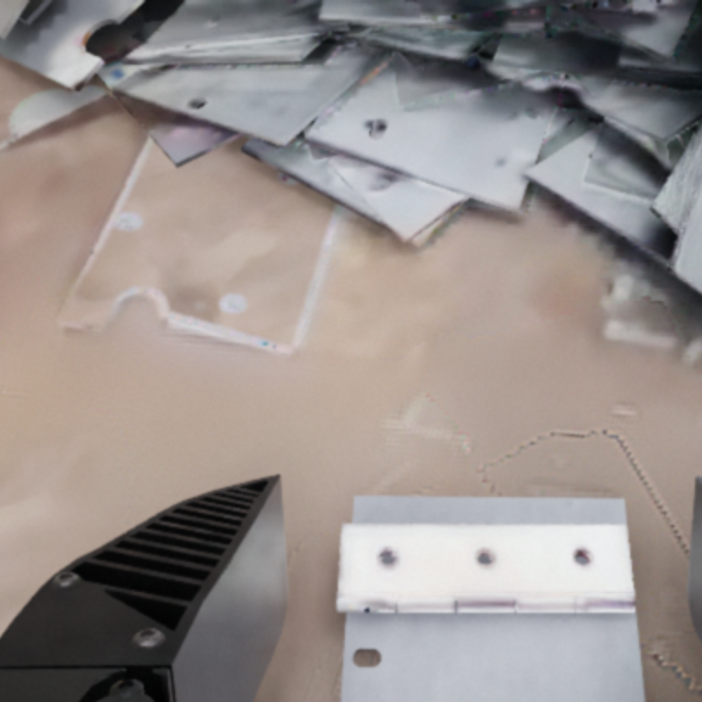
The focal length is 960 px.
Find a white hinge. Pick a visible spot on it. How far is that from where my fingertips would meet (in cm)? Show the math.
Where the fingertips would meet: at (484, 519), depth ≈ 18.4 cm
White hinge: at (428, 559), depth ≈ 19.1 cm
Ahead = object depth − fingertip depth = 19.1 − 18.4 = 0.7 cm
Right of the fingertips ≈ -1.1 cm
Down from the fingertips ≈ 0.9 cm
Straight-line distance = √(ahead² + right² + down²) = √(0.7² + (-1.1)² + 0.9²) = 1.6 cm
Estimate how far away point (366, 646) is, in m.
0.19
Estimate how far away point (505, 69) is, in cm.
25.5
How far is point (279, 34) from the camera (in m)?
0.25
